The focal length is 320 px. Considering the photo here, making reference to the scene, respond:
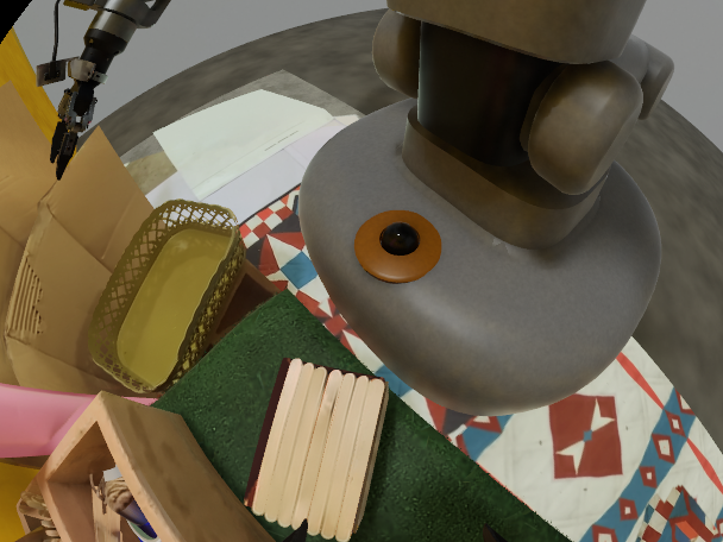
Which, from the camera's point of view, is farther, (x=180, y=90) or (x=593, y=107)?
(x=180, y=90)

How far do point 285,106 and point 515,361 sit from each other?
1.05m

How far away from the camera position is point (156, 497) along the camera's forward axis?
0.437 feet

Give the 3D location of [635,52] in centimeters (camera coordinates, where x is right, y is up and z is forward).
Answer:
(34.1, 29.9, 24.1)

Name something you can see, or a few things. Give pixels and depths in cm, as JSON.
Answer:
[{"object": "olive basket", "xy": [175, 295], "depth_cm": 42.5}, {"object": "white paper", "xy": [214, 158], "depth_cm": 86.7}, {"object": "stick-covered red box", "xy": [321, 424], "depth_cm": 18.6}]

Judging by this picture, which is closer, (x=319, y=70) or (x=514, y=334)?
(x=514, y=334)

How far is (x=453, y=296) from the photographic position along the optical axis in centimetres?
30.9

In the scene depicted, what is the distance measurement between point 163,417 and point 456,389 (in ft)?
0.95

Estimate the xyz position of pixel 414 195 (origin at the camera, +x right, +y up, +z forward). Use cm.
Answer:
(6.3, 9.2, 37.9)

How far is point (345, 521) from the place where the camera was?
152 millimetres

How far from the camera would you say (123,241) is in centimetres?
53.9

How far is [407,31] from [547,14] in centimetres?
15.7

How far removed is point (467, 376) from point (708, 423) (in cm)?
78.9

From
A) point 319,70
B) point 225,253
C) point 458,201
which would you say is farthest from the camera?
point 319,70

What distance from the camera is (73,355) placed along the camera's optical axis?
12.80 inches

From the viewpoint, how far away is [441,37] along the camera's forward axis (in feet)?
0.65

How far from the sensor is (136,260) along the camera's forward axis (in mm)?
583

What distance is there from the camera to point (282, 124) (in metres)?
0.93
